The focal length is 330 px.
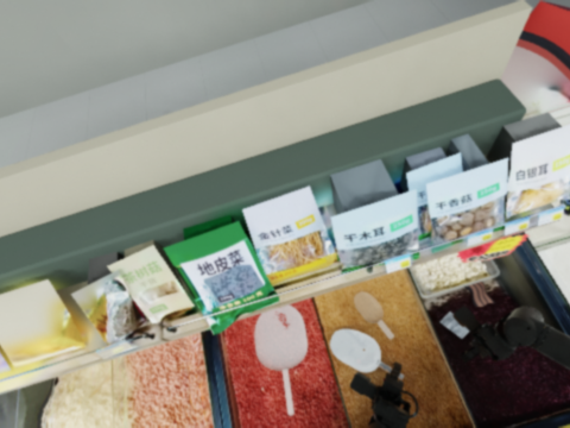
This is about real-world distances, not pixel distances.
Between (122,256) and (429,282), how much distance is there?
1.123 metres

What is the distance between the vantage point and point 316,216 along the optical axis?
916 millimetres

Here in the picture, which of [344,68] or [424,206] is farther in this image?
[424,206]

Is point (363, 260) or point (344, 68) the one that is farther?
point (363, 260)

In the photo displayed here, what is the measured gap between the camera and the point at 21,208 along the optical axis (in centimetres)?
93.6

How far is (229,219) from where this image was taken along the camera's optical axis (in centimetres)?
93.6

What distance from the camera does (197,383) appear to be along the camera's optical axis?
51.27 inches

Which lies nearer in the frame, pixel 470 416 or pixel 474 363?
pixel 470 416

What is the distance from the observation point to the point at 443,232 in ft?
2.845

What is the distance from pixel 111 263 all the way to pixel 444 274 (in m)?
1.206

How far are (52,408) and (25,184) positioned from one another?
1079mm

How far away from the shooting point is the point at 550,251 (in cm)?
128.9

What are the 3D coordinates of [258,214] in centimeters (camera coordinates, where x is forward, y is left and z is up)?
(90.6, 7.1, -0.1)

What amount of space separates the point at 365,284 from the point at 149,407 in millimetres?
970

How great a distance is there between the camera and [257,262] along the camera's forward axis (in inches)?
35.71

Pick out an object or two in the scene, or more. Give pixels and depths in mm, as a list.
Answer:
- green white bag (233, 258): 891 mm

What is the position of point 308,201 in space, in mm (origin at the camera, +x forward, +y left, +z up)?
(905, -64, 34)

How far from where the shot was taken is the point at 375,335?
4.072ft
